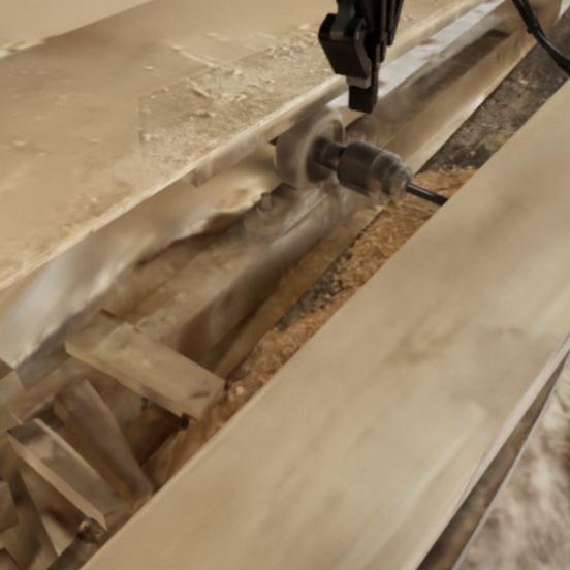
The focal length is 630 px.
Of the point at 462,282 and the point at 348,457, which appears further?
the point at 462,282

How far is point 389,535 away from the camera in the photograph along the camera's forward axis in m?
0.397

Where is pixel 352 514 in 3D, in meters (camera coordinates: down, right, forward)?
(0.149, 0.044, 0.408)

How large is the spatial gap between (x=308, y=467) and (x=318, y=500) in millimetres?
24

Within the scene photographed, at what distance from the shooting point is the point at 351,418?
45.4 cm

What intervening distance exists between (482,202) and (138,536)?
1.343 ft

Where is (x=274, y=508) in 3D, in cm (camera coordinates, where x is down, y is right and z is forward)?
(14.7, -0.7, 41.7)

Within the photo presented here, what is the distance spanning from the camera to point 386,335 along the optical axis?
500 millimetres

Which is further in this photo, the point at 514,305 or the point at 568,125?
the point at 568,125

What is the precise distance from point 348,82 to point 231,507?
33.2 centimetres

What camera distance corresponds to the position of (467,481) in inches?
16.85

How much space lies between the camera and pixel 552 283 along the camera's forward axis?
1.696ft

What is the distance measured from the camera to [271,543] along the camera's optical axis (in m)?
0.402

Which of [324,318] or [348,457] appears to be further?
[324,318]

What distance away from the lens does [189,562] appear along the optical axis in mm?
400

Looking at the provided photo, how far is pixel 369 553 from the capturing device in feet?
1.282

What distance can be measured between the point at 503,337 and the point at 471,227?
0.124 metres
